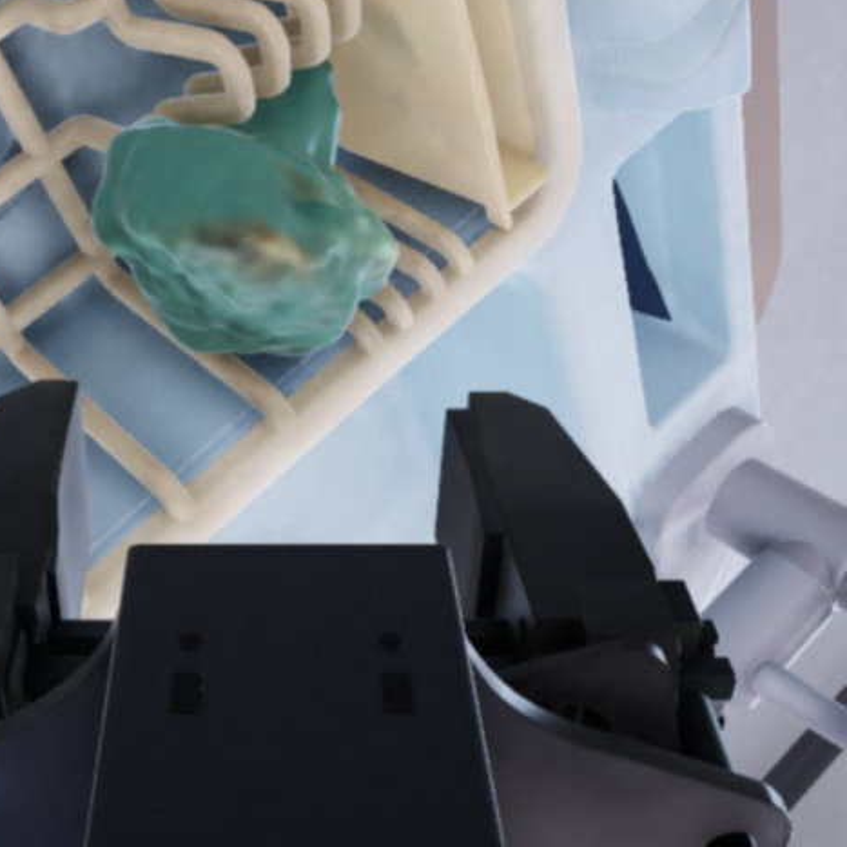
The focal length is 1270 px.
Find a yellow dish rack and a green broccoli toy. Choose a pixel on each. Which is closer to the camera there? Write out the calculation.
Yellow dish rack: pixel (436, 109), depth ≈ 23.8 cm
Green broccoli toy: pixel (276, 200), depth ≈ 20.6 cm
Compare the depths: 20.6 < 23.8
Answer: green broccoli toy
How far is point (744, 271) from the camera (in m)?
0.335
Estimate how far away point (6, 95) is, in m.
0.228
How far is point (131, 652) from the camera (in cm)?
9.6
